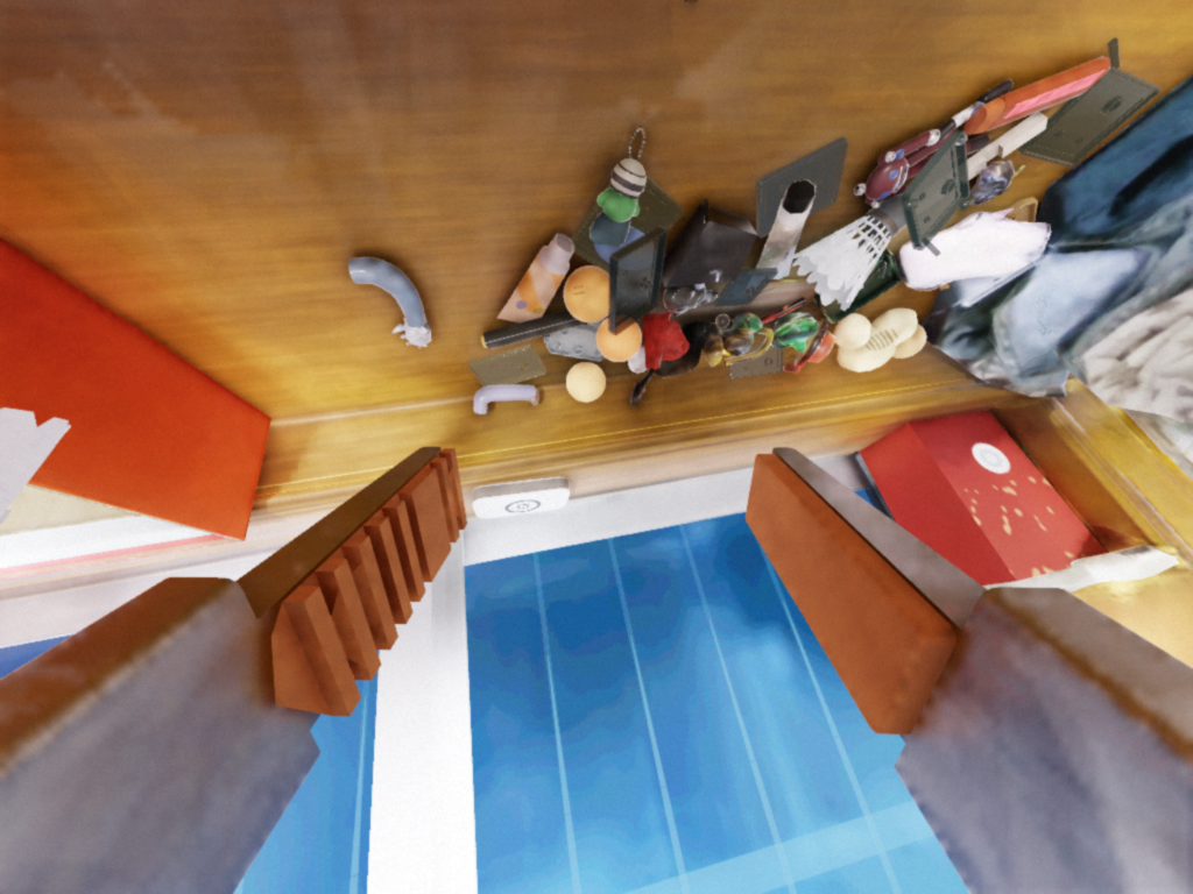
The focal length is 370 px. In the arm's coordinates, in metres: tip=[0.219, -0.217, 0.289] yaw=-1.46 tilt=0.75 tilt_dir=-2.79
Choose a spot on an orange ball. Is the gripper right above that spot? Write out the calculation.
Orange ball: pixel (594, 291)
Where the gripper would land: (504, 38)
Error right in the image ≈ 0.031 m
Error up in the image ≈ -0.114 m
Image right, in the arm's axes = (cos(yaw), sin(yaw)) = (cos(-1.46), sin(-1.46)) = (0.111, -0.994)
Image up, in the arm's axes = (-sin(yaw), cos(yaw)) = (0.994, 0.111)
Move = error right * image right + error up * image up = 0.031 * (0.111, -0.994) + (-0.114) * (0.994, 0.111) = (-0.110, -0.043) m
Goal = tip + move = (0.219, -0.217) + (-0.110, -0.043) = (0.109, -0.260) m
Distance to move = sqrt((-0.110)^2 + (-0.043)^2) = 0.118 m
Lined up (within 0.02 m)? 0.118 >= 0.02, so no
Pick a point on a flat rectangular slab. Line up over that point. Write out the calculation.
Flat rectangular slab: pixel (531, 367)
Where the gripper would land: (504, 38)
Error right in the image ≈ -0.027 m (as if seen from straight overhead; perspective puts the point's pixel right of the landing spot)
Error up in the image ≈ -0.216 m
Image right, in the arm's axes = (cos(yaw), sin(yaw)) = (cos(-1.46), sin(-1.46)) = (0.111, -0.994)
Image up, in the arm's axes = (-sin(yaw), cos(yaw)) = (0.994, 0.111)
Move = error right * image right + error up * image up = -0.027 * (0.111, -0.994) + (-0.216) * (0.994, 0.111) = (-0.218, 0.003) m
Goal = tip + move = (0.219, -0.217) + (-0.218, 0.003) = (0.001, -0.214) m
Distance to move = sqrt((-0.218)^2 + 0.003^2) = 0.218 m
Lined up to begin with (within 0.02 m)? 0.218 >= 0.02, so no
